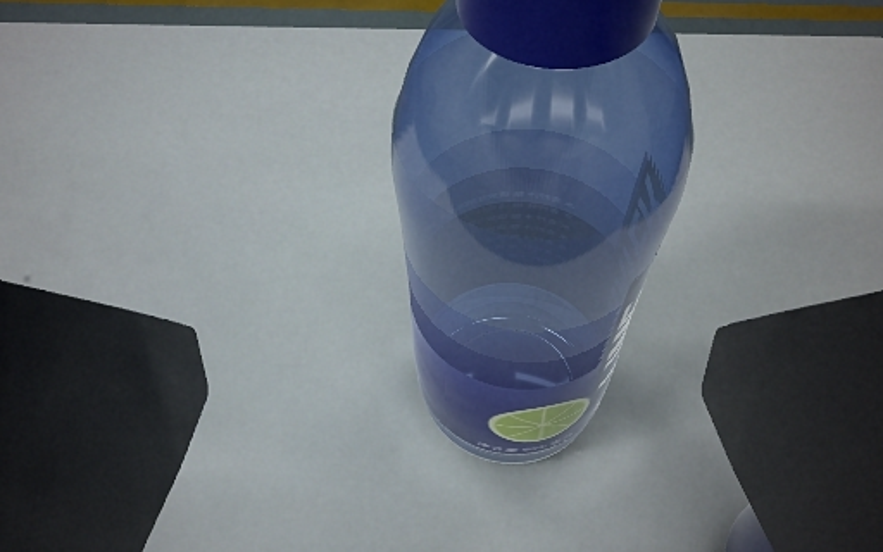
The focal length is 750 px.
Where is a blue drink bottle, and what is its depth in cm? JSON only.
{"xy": [511, 159], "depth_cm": 15.2}
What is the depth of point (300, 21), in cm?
167.5
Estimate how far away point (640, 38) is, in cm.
14.4
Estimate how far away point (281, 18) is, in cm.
168.3
